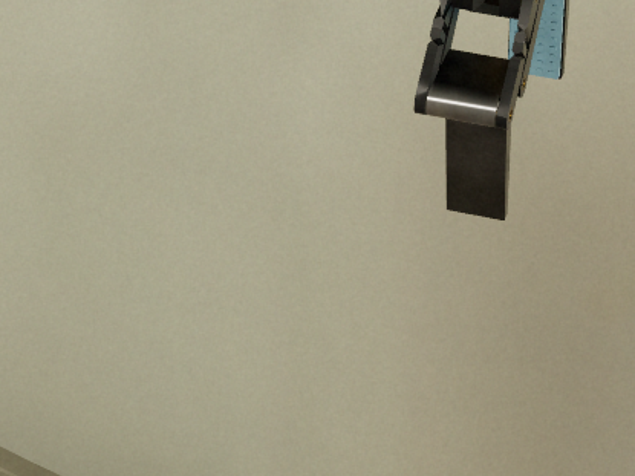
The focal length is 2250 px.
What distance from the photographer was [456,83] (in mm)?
815

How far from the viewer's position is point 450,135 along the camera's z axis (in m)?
0.848

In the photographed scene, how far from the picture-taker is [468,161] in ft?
2.804

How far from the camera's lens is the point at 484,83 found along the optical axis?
0.814 metres

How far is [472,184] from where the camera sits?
86.3cm

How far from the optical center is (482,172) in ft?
2.809
